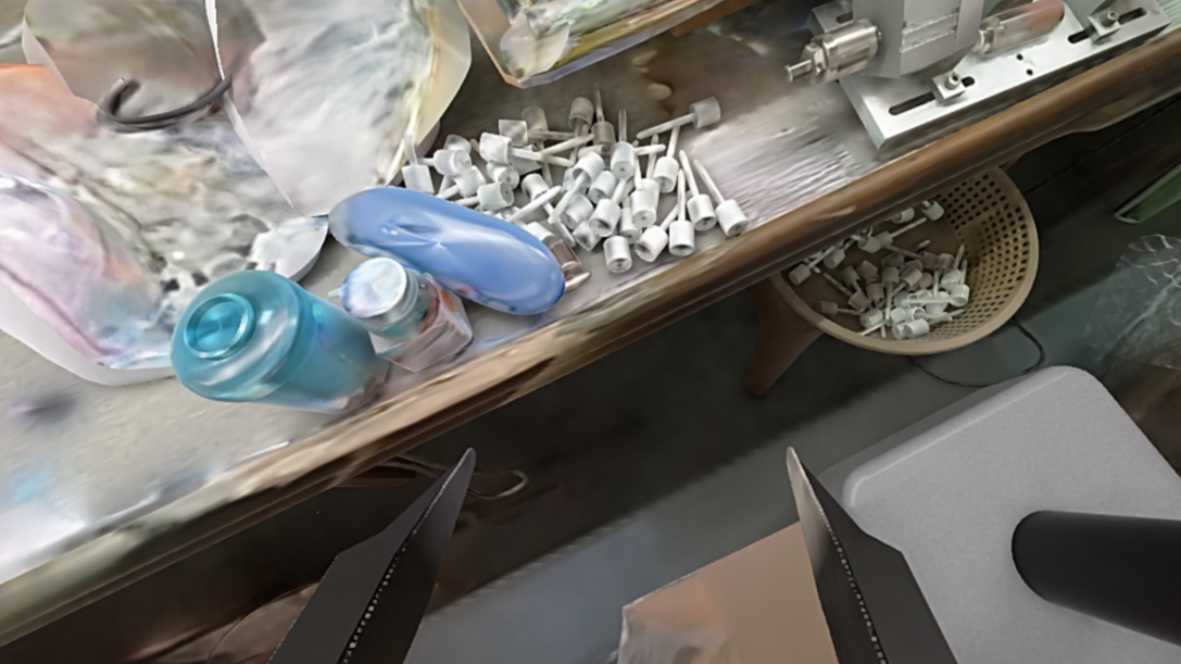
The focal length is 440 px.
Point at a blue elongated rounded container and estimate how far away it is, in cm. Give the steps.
Location: (406, 236)
Edges: (342, 199), (563, 291)
Span in the image = sqrt((563 - 342)^2 + (291 - 199)^2) = 239 px
Physical span: about 17.2 cm
Depth = focal length * physical span / span in the image = 440 * 17.2 / 239 = 31.7 cm
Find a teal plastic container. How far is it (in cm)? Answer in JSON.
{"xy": [354, 365], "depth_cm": 30.6}
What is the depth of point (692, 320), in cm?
107.1
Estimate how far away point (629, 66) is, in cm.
42.0
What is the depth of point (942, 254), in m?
0.60
